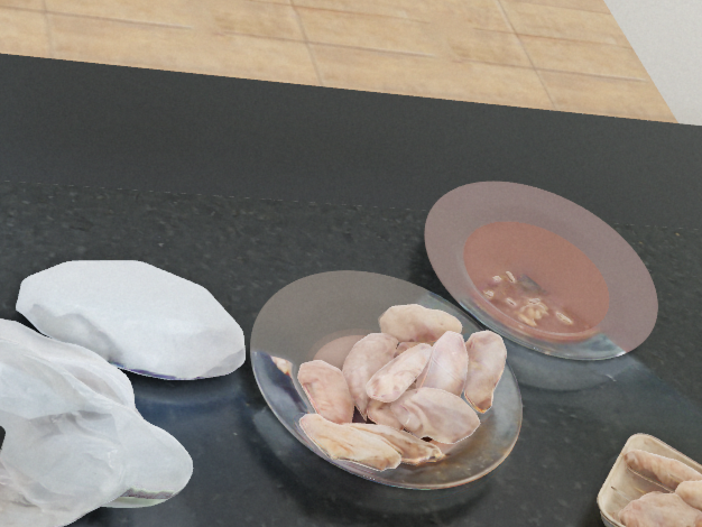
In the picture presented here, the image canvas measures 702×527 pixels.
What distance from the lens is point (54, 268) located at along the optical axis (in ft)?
3.746

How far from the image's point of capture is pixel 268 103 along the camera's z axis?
1441 mm

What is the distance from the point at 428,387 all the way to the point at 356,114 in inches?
15.52

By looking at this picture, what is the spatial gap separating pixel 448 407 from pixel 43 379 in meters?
0.342

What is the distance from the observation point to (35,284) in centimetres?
111.8

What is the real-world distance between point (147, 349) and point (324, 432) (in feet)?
0.490

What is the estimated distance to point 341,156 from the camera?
1415 mm

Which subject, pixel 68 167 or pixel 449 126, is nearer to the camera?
pixel 68 167

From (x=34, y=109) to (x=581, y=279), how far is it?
537 mm

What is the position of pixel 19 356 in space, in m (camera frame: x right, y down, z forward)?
(-0.224, 0.063, 0.974)

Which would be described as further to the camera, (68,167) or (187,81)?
(187,81)

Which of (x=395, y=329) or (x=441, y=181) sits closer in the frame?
(x=395, y=329)

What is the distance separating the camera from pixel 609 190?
1.518m

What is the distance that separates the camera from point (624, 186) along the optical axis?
5.025ft

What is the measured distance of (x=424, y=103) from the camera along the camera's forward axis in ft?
5.013

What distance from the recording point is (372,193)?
1388 millimetres

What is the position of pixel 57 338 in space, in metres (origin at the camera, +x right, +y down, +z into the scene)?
(-0.223, 0.057, 1.093)
